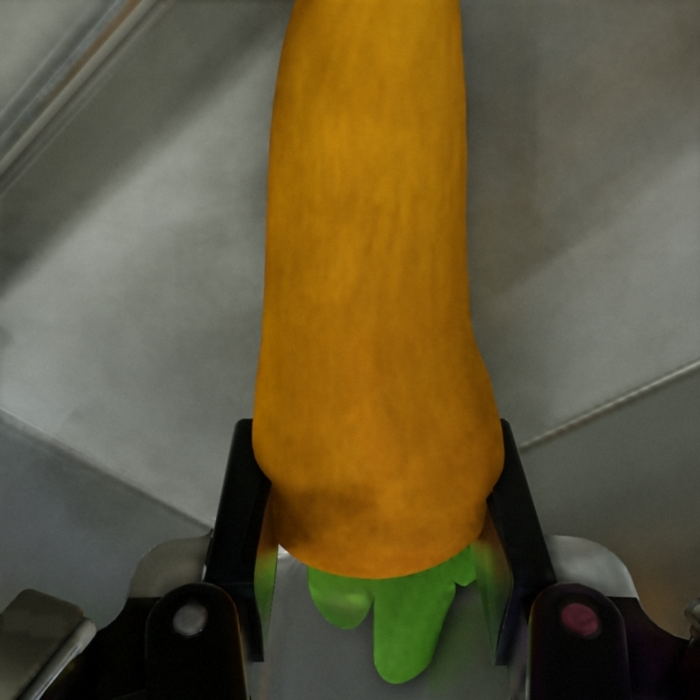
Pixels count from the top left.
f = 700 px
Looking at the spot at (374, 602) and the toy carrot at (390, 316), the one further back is the spot at (374, 602).
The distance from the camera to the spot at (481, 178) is 13.7 cm.
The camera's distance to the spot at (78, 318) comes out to 16.4 cm.
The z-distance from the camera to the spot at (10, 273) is 15.4 cm.
